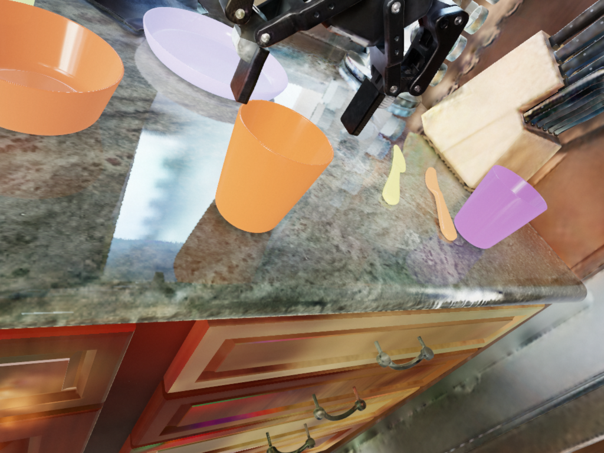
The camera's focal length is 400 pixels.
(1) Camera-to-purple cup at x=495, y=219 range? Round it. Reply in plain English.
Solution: The camera's distance to the purple cup at x=495, y=219 comes out to 0.47 m.
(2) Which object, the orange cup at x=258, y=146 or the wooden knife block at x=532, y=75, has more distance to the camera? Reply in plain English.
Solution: Of the two, the orange cup at x=258, y=146 and the wooden knife block at x=532, y=75, the farther is the wooden knife block.
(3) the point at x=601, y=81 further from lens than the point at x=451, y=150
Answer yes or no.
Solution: no
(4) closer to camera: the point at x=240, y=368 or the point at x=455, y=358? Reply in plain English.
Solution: Checking the point at x=240, y=368 against the point at x=455, y=358, the one with less depth is the point at x=240, y=368.
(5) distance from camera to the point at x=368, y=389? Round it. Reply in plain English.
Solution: The range from the camera to the point at x=368, y=389 is 0.68 m.
